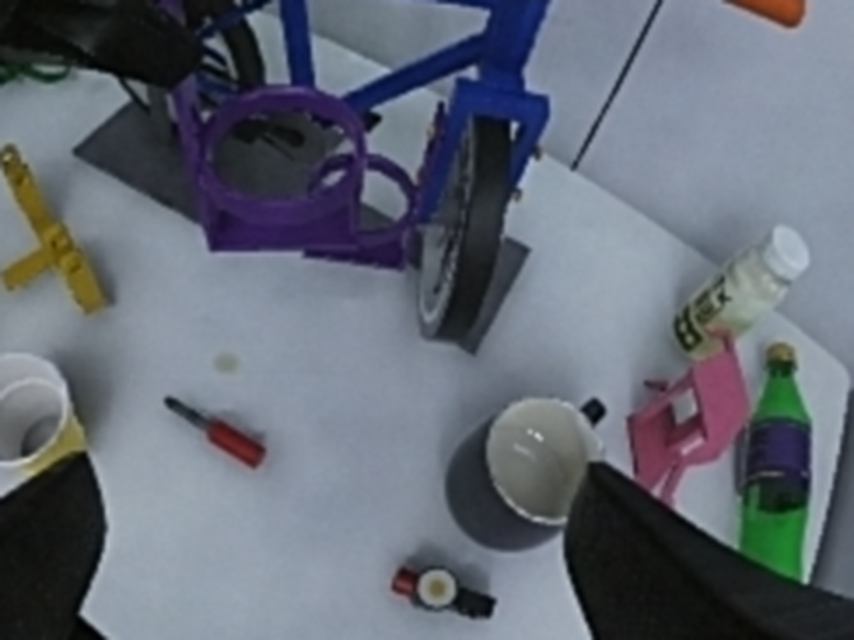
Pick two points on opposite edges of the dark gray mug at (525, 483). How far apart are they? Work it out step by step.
Physical size ≈ 9.9 cm
Endpoints: (525, 395), (525, 552)
Size in the image = 552 - 395 = 157 px
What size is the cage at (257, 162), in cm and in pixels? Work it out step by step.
Physical size ≈ 7.5 cm
Endpoints: (185, 162), (366, 162)
Size in the image = 366 - 185 = 181 px
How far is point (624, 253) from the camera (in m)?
0.544
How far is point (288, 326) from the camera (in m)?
0.471
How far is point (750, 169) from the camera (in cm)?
45.8
